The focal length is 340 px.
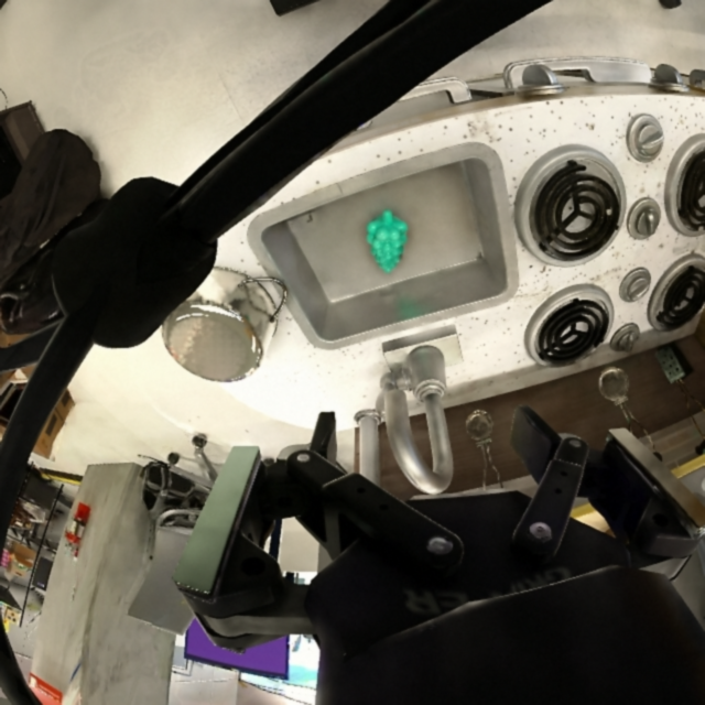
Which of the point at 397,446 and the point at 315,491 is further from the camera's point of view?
the point at 397,446

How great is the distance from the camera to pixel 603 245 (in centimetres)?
28.3

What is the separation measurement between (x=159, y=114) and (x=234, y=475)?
963 millimetres

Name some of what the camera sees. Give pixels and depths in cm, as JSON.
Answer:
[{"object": "green toy", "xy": [382, 240], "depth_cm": 34.8}, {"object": "tap spout", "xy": [438, 430], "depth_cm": 32.6}, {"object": "hob knob", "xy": [646, 224], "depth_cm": 26.3}, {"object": "bag", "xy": [45, 204], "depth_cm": 52.3}, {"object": "hanging utensil", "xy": [476, 420], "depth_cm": 40.9}, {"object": "silver pot", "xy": [236, 346], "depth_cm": 33.5}]

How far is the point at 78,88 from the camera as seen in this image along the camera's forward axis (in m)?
0.53

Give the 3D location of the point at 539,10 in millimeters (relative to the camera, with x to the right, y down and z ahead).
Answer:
(436, -799, 428)

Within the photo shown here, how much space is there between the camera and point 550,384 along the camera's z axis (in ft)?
1.49

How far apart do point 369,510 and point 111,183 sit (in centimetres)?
111.7

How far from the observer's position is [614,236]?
0.919ft

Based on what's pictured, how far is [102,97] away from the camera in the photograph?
1.866 feet

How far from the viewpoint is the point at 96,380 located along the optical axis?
4.552 feet

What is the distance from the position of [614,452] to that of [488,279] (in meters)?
0.31

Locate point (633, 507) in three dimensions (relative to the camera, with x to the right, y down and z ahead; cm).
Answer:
(9.5, 5.2, 8.1)

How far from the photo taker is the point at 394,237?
1.131 feet

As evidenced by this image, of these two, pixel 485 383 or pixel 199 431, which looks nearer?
pixel 485 383

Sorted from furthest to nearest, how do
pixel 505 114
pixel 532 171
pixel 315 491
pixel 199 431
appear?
pixel 199 431, pixel 532 171, pixel 505 114, pixel 315 491

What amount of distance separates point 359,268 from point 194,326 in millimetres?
208

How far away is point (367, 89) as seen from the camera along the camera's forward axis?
20 millimetres
